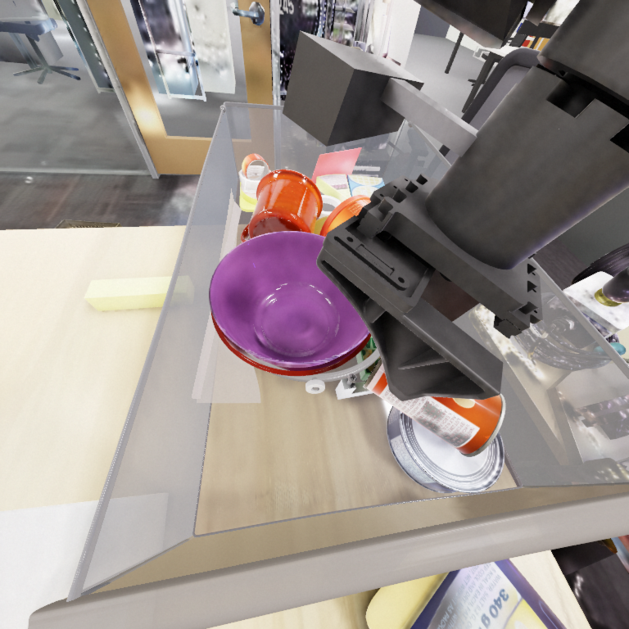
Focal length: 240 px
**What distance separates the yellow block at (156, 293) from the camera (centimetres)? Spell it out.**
Twenty-six centimetres.

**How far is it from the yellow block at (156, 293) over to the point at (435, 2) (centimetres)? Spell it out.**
Twenty-nine centimetres.

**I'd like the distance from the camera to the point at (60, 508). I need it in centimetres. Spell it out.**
Ten centimetres.

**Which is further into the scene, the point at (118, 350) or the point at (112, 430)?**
The point at (118, 350).

